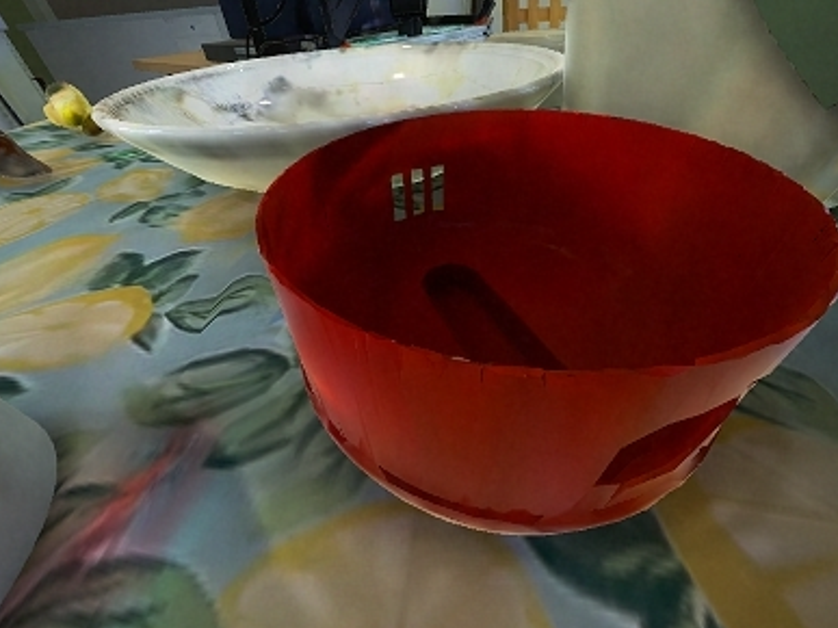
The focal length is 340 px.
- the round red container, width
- approximately 0.073 metres
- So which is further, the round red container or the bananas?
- the bananas
